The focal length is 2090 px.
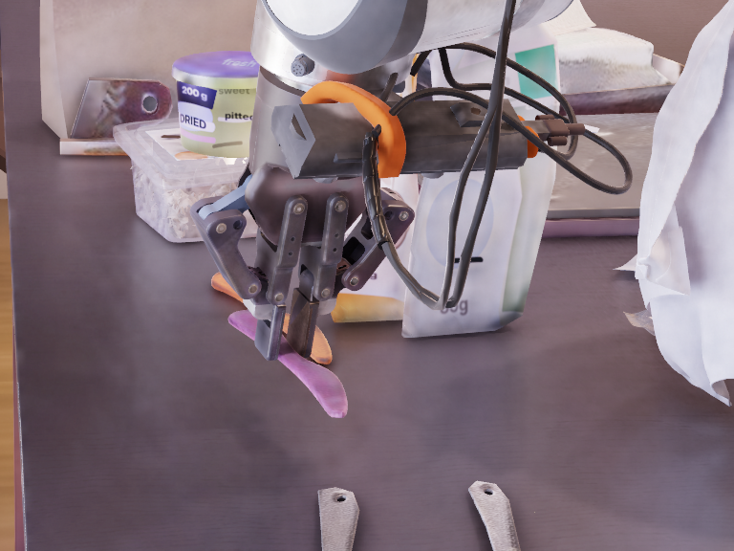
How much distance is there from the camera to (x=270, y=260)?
118.7 centimetres

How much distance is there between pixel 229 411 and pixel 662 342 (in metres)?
0.26

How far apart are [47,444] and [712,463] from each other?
38.3cm

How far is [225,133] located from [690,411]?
0.44 meters

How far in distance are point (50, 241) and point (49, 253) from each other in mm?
30

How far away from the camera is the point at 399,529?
1108 millimetres

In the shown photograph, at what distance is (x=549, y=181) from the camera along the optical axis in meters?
1.38

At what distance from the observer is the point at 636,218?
1621 mm

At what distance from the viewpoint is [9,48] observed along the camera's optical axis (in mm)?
2156

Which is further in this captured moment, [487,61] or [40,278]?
[40,278]

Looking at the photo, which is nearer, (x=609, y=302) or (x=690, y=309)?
(x=690, y=309)

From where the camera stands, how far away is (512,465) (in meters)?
1.20

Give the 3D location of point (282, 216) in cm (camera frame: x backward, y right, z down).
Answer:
(-117.1, -4.7, -3.3)

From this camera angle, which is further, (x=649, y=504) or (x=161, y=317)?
(x=161, y=317)

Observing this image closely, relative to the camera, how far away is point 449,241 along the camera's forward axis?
0.92m

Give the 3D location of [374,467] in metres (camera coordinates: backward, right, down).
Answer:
(-1.184, 0.004, 0.108)

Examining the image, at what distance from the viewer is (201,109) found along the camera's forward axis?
1.55 meters
